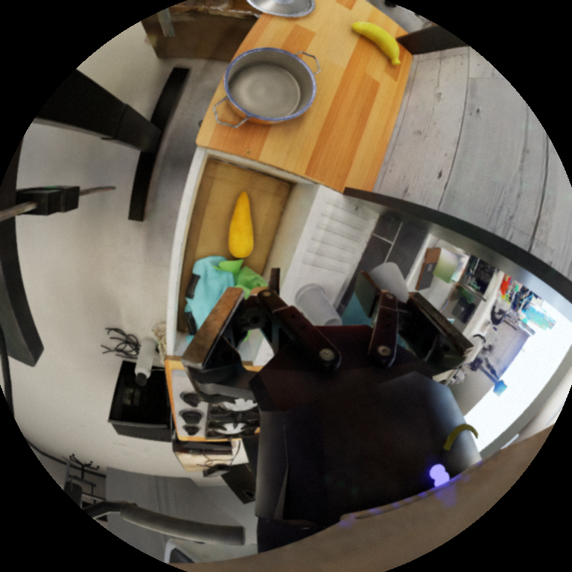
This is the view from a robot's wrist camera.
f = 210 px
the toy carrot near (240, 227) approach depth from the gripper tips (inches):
5.9
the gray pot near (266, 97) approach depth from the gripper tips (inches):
3.9
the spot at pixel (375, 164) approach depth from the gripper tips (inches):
5.8
